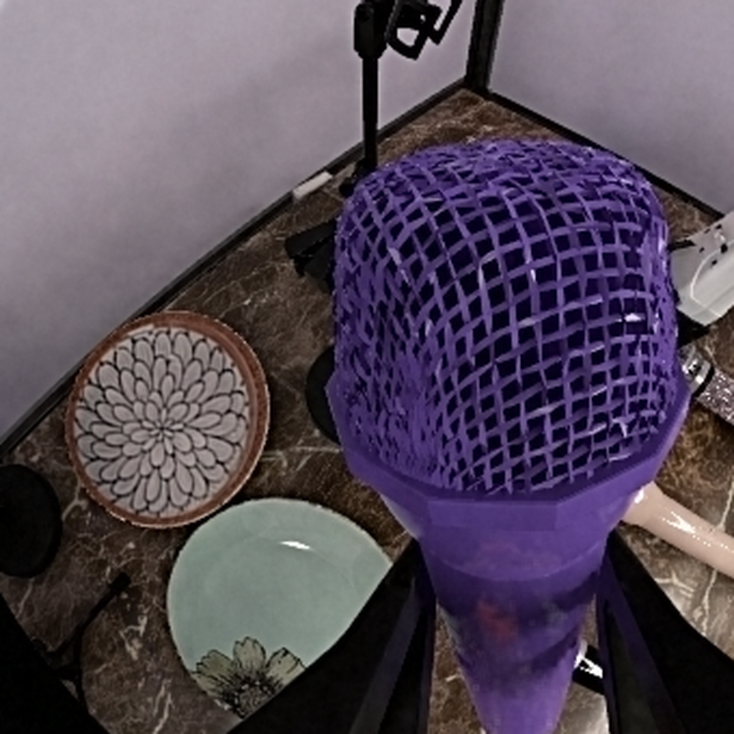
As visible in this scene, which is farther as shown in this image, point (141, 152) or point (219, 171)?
point (219, 171)

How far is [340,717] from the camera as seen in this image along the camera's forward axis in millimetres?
55

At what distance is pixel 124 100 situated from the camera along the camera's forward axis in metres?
0.37

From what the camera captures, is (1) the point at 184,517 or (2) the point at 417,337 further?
(1) the point at 184,517

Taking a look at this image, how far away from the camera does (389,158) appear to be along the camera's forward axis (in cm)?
62.9

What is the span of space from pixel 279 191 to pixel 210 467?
1.163ft

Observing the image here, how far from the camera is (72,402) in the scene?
461 mm

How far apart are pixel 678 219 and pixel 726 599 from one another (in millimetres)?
486

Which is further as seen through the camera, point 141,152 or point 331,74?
point 331,74

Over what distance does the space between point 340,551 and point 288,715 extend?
36.8cm

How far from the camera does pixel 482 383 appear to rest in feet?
0.15

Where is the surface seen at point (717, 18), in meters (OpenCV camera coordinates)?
(0.422, -0.418, 0.399)

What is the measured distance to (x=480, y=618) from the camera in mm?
83

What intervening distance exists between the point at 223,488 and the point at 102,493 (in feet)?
0.40

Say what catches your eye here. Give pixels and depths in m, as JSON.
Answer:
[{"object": "pale pink microphone", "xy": [676, 523], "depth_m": 0.361}, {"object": "purple microphone", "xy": [447, 257], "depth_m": 0.042}, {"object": "white petal patterned plate", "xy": [206, 406], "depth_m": 0.475}]

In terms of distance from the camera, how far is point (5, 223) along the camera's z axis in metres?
0.36

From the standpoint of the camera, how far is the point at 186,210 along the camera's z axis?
51.7 cm

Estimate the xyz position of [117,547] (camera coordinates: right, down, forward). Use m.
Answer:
(-0.235, 0.176, 0.421)
